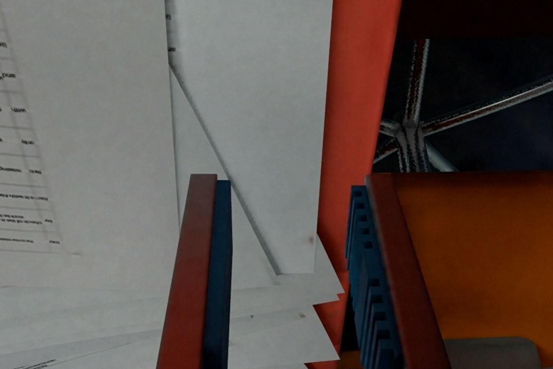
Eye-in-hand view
Query: Is the spot at 338,332 on the left or right of the gripper as seen in the photo? Use a full sentence.
Result: To line up with the spot at 338,332, the gripper must shift right.
Query: How far forward of the tool tip is the spot at 338,332, along the tool axis, in cm? Use a full sentence.
Result: Only counting the approach direction, the spot at 338,332 is forward of the fingertip plane by 14.2 cm.
